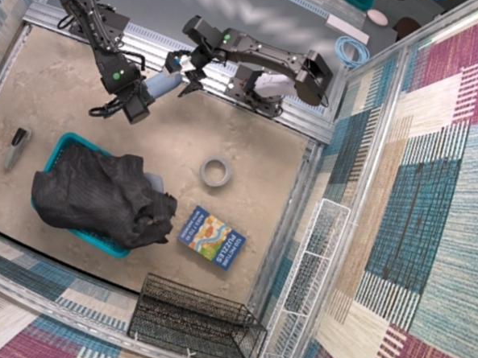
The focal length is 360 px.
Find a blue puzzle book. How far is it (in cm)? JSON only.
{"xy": [205, 229], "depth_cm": 113.1}
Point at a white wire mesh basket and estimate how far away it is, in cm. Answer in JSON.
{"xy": [321, 200], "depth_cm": 88.8}
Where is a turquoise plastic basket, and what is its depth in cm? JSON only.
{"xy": [65, 137], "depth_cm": 94.3}
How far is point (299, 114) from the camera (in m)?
1.268
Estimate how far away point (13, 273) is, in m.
0.817
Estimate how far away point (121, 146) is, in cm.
109.1
